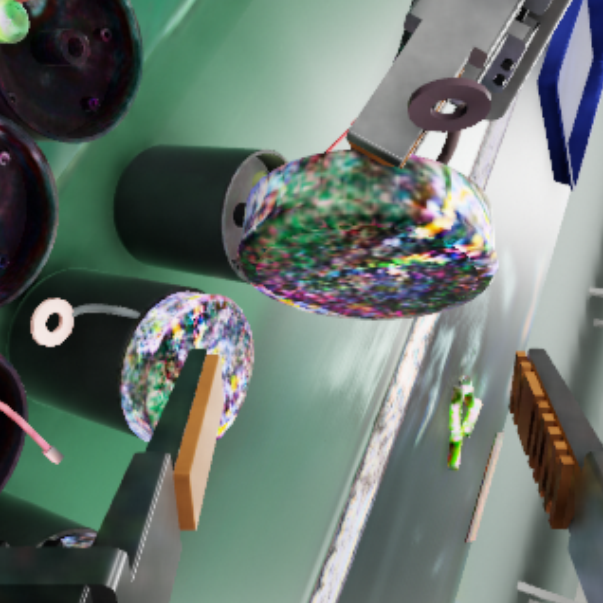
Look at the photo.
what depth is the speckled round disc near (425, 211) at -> 172 mm.
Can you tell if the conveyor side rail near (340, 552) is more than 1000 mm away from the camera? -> No.
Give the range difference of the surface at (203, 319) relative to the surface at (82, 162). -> -60 mm.
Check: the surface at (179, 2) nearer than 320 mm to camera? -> No.
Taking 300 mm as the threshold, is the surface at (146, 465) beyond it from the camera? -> No.
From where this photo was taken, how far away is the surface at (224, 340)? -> 345 mm.
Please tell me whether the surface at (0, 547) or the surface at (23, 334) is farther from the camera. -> The surface at (23, 334).
